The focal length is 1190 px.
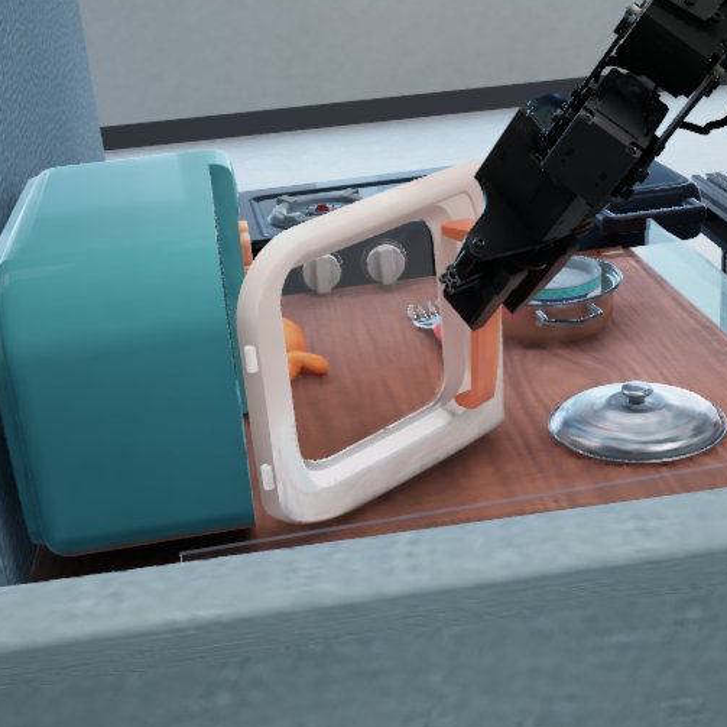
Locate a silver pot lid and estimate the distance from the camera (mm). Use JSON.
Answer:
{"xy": [632, 422], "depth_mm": 617}

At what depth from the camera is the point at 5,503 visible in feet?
1.77

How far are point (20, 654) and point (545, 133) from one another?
0.29 meters

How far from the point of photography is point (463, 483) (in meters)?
0.60

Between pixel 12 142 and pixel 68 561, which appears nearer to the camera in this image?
pixel 68 561

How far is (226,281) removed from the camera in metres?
0.66

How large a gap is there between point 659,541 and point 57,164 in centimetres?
61.0

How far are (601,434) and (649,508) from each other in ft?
0.91

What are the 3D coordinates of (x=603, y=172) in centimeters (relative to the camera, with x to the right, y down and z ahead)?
(9.6, -7.6, 47.2)

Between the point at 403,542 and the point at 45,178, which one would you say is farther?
the point at 45,178

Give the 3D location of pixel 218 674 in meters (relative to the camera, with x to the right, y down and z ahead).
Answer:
(-0.046, 0.099, 0.382)

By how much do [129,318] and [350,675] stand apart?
0.615 ft

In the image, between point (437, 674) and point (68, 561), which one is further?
point (68, 561)

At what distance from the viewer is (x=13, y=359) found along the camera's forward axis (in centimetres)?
49.3

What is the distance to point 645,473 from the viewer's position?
1.942 feet

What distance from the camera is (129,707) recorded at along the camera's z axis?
0.38 metres

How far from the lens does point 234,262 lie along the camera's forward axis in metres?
0.66

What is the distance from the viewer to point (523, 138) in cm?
51.5
